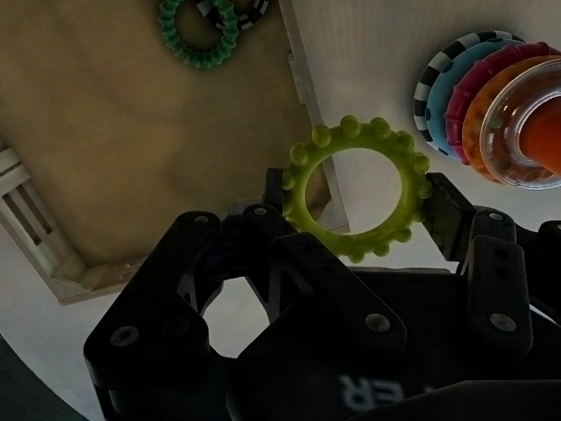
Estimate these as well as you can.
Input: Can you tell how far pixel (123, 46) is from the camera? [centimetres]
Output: 32 centimetres
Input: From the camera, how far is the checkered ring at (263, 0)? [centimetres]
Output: 29 centimetres
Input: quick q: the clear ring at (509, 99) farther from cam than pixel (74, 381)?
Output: No
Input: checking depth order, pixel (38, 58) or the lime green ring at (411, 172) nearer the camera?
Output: The lime green ring at (411, 172)
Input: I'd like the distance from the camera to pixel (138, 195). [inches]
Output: 15 inches
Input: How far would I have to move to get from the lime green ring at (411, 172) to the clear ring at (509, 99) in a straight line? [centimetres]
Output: 12 centimetres
